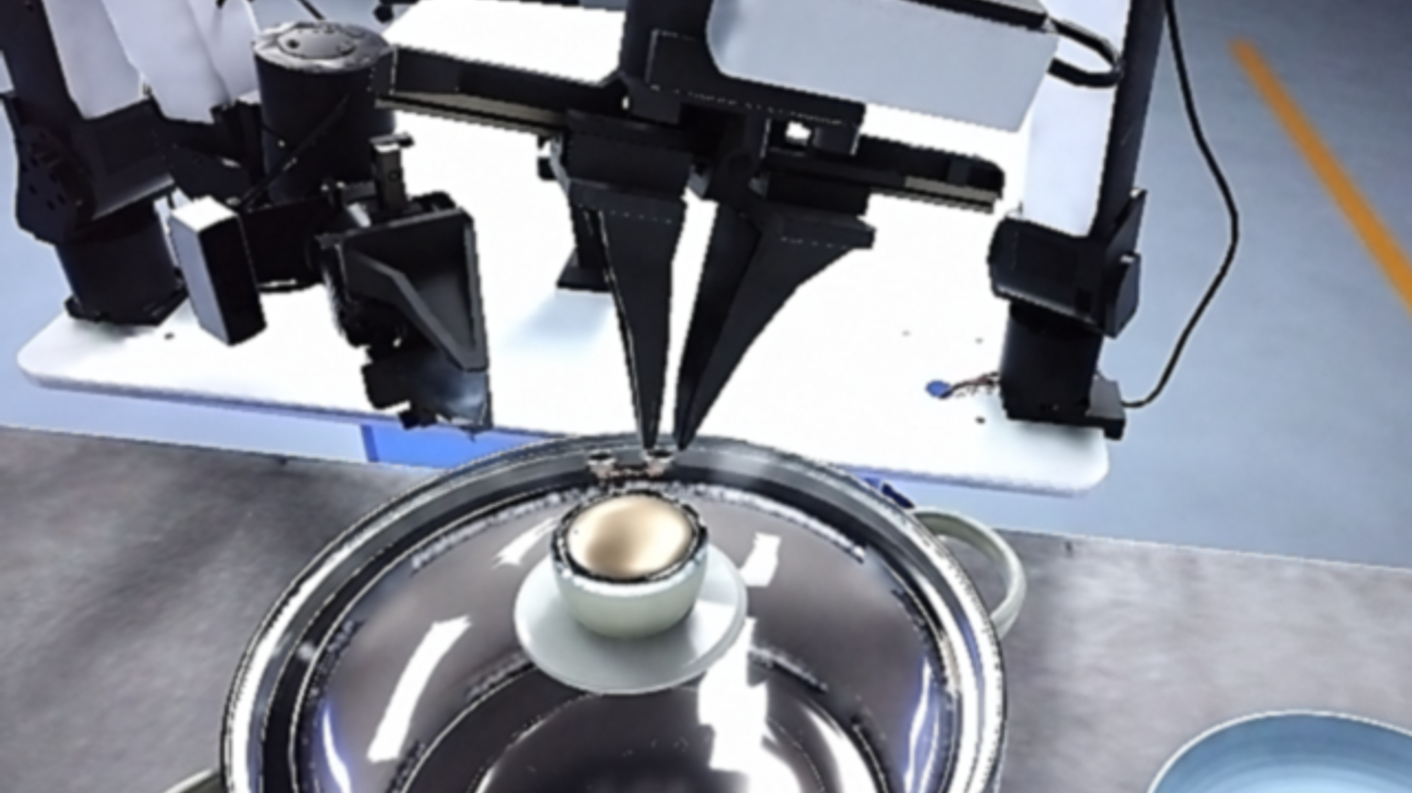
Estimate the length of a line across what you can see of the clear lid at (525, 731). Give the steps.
Actual size ≈ 22.5 cm
Edge pixels: (220, 731), (1003, 731)
Size in the image = 1003 - 220 = 783 px
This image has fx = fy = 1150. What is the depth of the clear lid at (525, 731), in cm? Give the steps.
Distance from the camera = focal length * actual size / size in the image = 1150 * 22.5 / 783 = 33.0 cm
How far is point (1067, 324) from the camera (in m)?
0.69
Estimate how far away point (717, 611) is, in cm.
34.4
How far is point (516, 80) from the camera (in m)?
0.28
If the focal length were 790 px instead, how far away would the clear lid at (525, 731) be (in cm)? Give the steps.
Distance from the camera = focal length * actual size / size in the image = 790 * 22.5 / 783 = 22.7 cm
